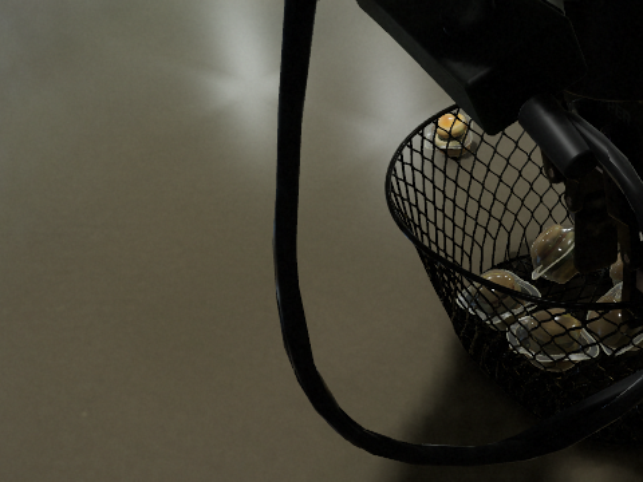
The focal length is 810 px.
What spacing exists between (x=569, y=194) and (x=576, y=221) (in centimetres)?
1.6

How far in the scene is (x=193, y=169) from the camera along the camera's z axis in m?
0.66

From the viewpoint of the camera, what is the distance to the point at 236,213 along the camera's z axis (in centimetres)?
59.9

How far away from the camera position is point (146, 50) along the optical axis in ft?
2.91

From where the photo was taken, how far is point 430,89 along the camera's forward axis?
2.285ft

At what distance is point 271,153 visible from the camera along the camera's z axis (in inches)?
25.97

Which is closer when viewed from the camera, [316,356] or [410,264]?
[316,356]

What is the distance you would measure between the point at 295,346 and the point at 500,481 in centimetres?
19.4

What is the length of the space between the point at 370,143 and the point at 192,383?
0.857ft

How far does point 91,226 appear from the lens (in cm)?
62.2

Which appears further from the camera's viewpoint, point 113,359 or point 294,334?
point 113,359

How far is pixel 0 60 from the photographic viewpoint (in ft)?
3.09

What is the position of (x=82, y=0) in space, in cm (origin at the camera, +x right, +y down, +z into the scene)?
(-30.9, -31.1, 106.5)

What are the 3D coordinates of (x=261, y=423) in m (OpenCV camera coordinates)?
(-0.032, 0.097, 0.433)

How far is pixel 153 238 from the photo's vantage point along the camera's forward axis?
59.3 centimetres

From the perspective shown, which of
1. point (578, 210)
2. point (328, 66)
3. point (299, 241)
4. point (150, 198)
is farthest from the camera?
point (328, 66)

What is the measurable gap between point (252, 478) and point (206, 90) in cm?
46.1

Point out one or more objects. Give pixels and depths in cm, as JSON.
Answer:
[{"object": "black wire mesh basket", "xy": [432, 267], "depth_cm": 38.0}]
